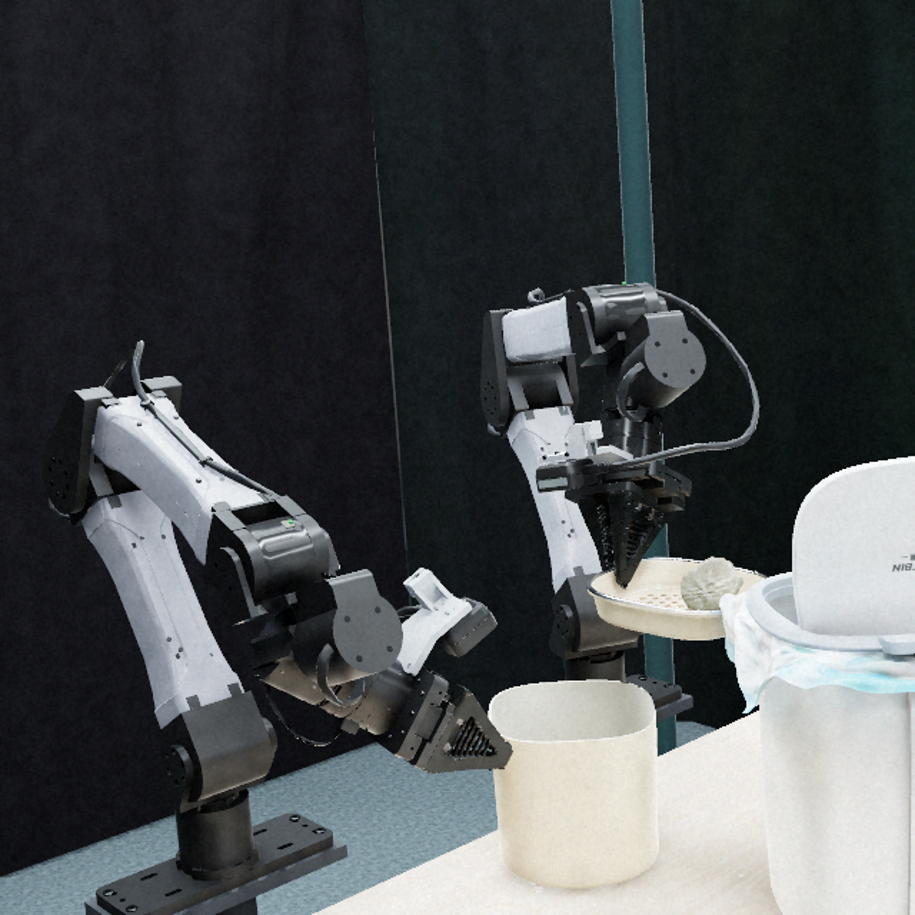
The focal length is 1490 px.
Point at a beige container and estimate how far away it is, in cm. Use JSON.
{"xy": [556, 735], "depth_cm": 133.1}
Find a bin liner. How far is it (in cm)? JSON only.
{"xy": [859, 668], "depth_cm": 99.3}
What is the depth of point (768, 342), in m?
2.90
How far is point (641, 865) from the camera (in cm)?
123.1
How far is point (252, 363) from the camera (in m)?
2.97
